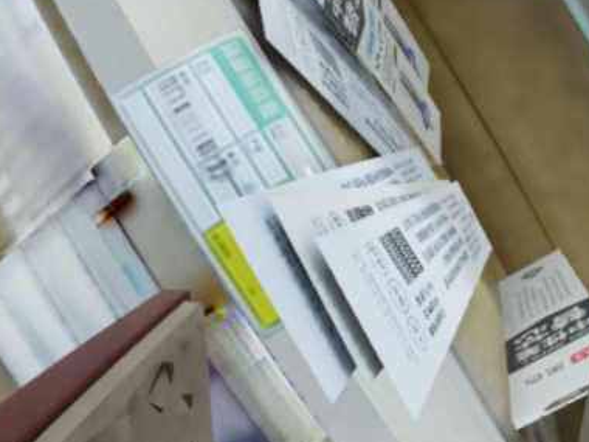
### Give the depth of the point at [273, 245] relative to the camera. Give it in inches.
4.0 in

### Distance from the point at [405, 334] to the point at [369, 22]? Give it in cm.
17.6 cm

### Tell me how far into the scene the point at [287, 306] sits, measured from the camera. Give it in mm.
95 mm

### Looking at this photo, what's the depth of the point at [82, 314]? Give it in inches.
11.3 in

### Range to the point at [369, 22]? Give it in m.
0.253 m

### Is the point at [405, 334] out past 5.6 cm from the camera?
yep

